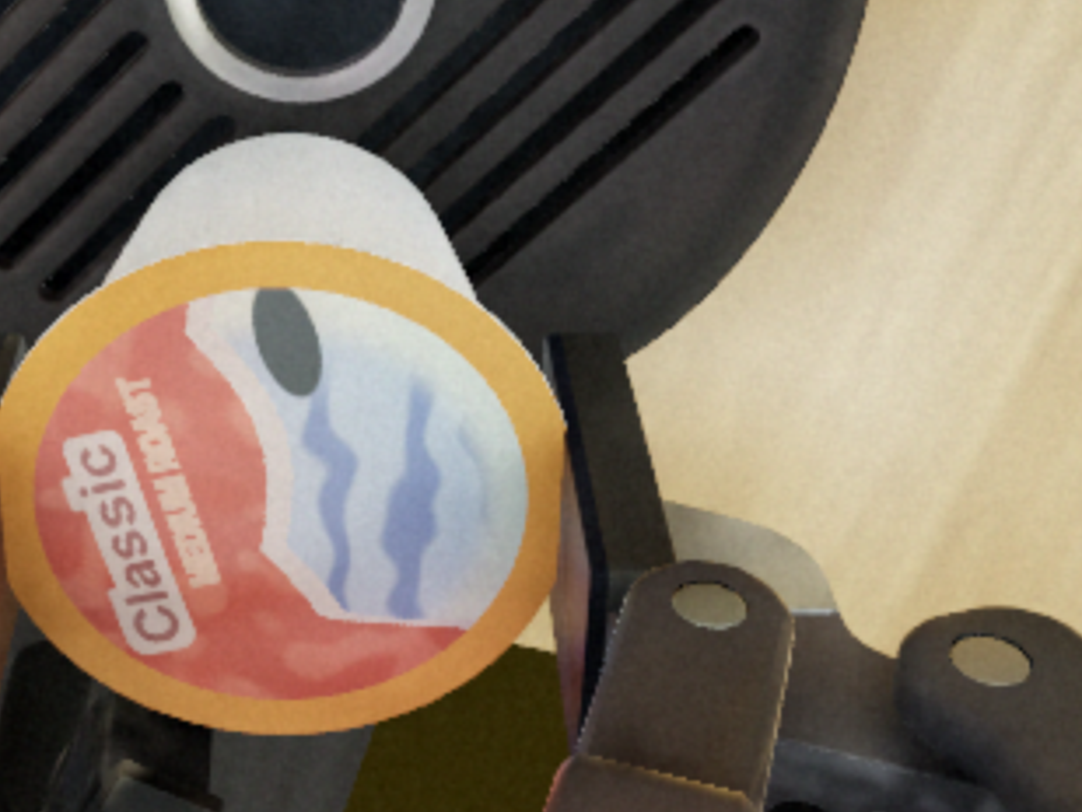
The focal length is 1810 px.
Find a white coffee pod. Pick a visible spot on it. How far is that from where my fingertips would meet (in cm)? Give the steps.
Where the fingertips would meet: at (287, 409), depth ≈ 17.5 cm
White coffee pod: at (330, 386), depth ≈ 15.0 cm
Forward = object depth - fingertip depth = 15.0 - 17.5 = -2.5 cm
Right of the fingertips ≈ 0.4 cm
Down from the fingertips ≈ -0.4 cm
Total distance = sqrt(forward^2 + right^2 + down^2) = sqrt((-2.5)^2 + 0.4^2 + (-0.4)^2) = 2.6 cm
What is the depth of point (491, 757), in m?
1.25
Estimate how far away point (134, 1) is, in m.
0.19
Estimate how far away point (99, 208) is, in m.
0.20
